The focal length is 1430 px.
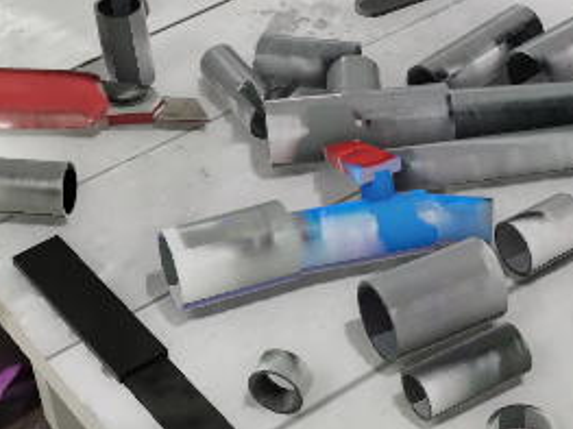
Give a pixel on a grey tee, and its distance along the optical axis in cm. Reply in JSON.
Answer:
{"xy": [375, 118], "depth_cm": 66.9}

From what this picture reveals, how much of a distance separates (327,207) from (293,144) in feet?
0.197

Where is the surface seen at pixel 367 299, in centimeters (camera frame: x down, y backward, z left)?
(3.5, -59.6, -3.4)

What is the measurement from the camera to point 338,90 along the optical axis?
2.255ft

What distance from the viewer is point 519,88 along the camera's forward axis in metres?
0.677

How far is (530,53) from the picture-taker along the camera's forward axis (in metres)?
0.698

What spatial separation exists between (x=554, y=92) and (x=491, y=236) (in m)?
0.093

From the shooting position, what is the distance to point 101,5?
734mm

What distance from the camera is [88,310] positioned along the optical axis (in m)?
0.615

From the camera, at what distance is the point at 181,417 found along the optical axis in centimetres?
57.0

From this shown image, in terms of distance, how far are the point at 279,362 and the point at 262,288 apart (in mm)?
64

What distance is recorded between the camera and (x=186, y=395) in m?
0.579

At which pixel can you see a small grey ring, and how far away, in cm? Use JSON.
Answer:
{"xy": [282, 399], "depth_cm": 57.4}

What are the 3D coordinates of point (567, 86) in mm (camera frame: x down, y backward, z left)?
(-61, -676, -134)

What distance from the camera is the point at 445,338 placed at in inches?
22.86

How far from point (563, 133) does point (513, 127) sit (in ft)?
0.081
